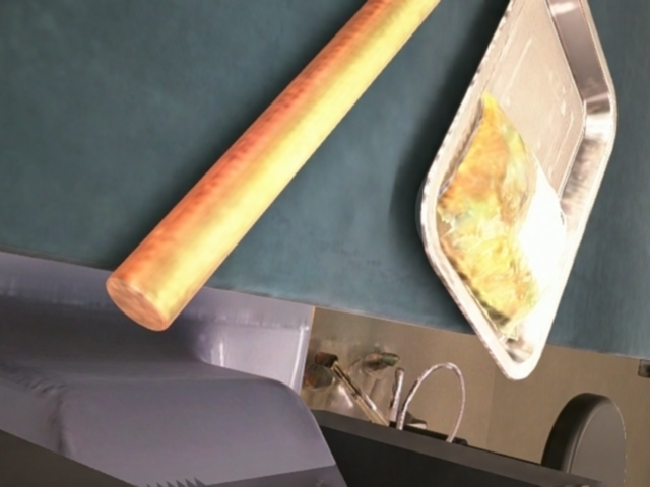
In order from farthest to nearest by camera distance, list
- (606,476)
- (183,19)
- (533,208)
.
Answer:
(606,476), (533,208), (183,19)

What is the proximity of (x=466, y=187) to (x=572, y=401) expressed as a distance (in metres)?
0.933

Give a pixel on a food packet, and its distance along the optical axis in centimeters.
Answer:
[483,227], 42.7 centimeters

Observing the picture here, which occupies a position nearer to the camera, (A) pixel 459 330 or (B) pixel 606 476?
(A) pixel 459 330

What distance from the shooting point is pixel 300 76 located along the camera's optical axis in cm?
32.5

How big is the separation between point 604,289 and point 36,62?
542 mm

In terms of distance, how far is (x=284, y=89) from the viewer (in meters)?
0.323

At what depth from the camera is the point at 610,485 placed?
1325 mm

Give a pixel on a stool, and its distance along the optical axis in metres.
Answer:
(583,449), 1.209 metres

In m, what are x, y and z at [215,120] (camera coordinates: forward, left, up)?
(0.306, 0.043, 0.049)

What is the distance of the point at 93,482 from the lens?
0.342 meters

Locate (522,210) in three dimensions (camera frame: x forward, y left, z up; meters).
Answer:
(0.445, -0.114, 0.019)

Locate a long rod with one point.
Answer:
(289, 122)

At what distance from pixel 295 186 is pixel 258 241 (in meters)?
0.033

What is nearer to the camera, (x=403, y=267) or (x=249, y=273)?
(x=249, y=273)

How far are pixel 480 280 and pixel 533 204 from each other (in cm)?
5.6

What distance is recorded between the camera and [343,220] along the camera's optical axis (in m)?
0.374

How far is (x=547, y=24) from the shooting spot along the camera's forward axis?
534 millimetres

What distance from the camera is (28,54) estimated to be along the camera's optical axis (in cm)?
24.5

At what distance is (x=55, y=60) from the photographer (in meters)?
0.252
